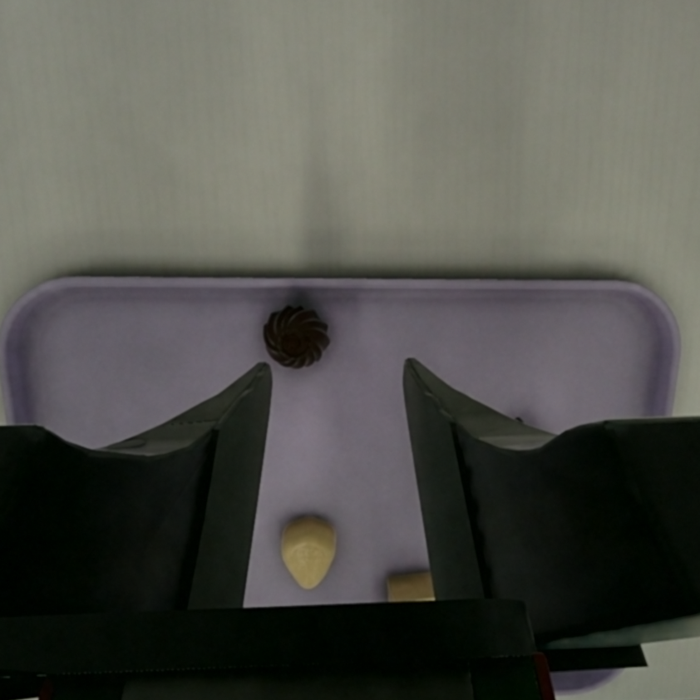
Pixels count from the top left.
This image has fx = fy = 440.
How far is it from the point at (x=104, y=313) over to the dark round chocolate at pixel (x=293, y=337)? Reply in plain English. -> Straight line: 89 millimeters.
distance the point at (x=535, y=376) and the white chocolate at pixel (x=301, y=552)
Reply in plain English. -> Somewhere around 141 millimeters.
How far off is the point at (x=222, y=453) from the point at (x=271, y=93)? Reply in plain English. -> ~165 millimeters
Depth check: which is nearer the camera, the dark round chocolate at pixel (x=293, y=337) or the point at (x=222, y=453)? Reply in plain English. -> Looks like the point at (x=222, y=453).
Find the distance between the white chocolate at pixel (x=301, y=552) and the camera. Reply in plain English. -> Depth: 206 millimeters.
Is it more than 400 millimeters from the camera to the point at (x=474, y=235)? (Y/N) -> N
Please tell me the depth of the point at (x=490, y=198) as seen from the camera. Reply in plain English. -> 201 millimeters from the camera.
